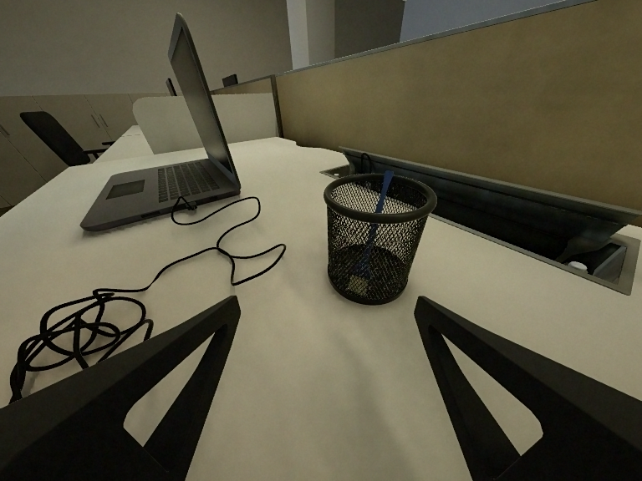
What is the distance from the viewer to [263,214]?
1.103ft

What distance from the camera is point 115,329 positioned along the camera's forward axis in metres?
0.16

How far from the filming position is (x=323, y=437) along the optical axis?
0.11 meters

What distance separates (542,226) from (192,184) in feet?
2.05

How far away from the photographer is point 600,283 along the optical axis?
18.9cm

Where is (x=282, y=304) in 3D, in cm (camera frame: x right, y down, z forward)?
(-3.7, 6.2, 18.7)

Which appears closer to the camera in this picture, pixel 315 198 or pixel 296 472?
pixel 296 472

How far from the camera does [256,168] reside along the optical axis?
56.7cm

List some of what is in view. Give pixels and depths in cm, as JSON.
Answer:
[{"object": "black mesh pen cup", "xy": [401, 278], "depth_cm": 16.9}, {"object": "black mouse cord", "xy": [17, 382], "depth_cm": 13.0}, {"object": "dark grey laptop", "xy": [156, 193], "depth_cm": 39.3}]

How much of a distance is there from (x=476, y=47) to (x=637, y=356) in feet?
1.61

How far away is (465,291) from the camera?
7.49 inches

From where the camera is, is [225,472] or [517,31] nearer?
[225,472]

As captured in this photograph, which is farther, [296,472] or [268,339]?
[268,339]

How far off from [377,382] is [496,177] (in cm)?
47.8

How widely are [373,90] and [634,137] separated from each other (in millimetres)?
489

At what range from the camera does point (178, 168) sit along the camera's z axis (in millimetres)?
541

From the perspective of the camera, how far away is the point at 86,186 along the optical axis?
0.50m

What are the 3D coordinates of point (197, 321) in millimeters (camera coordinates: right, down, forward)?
(-49, 32, 77)
